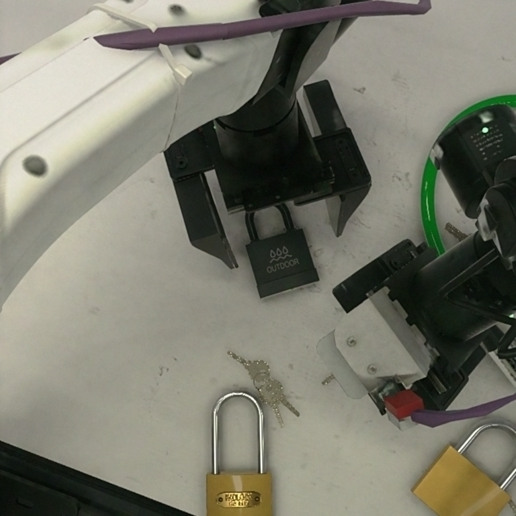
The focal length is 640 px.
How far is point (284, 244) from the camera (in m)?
0.57
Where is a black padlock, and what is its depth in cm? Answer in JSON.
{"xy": [281, 271], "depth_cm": 57.0}
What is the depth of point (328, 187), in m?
0.46
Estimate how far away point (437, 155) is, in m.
0.43
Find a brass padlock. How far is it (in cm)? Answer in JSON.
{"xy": [220, 496], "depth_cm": 55.6}
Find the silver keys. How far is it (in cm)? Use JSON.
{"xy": [254, 370], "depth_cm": 58.1}
